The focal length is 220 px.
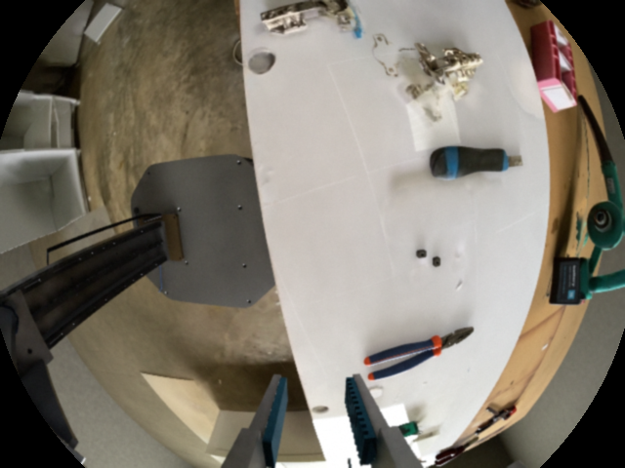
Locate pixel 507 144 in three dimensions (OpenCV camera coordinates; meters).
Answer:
(0.295, -0.135, 0.231)

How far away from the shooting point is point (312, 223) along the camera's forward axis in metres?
0.26

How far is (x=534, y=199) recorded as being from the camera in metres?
0.25

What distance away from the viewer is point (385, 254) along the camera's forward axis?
273 mm

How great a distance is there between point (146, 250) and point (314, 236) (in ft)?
1.93

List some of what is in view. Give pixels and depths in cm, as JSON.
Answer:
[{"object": "silver hinge", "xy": [436, 65], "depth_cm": 19.8}]

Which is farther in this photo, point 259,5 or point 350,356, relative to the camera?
point 350,356

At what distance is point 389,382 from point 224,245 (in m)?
0.62

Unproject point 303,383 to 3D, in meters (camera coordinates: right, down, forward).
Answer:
(-0.016, 0.264, 0.335)

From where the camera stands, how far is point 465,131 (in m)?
0.23

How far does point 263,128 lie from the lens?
23.4 cm

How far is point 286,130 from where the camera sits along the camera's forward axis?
0.771 ft

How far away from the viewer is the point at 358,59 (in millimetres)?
211

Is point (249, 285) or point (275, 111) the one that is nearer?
point (275, 111)

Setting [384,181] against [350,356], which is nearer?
[384,181]

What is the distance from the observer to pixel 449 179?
0.24 m

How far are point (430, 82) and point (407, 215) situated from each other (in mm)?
182

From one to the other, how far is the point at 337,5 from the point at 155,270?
3.151ft
